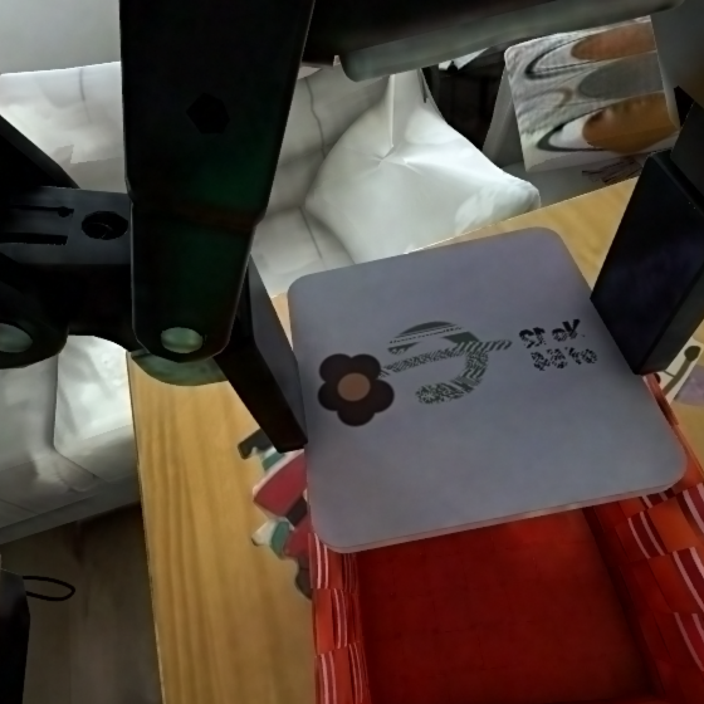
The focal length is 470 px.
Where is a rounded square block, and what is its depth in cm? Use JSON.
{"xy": [504, 319], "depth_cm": 10.6}
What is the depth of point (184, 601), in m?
0.233
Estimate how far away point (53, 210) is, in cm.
6.1
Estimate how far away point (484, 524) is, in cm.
8.6
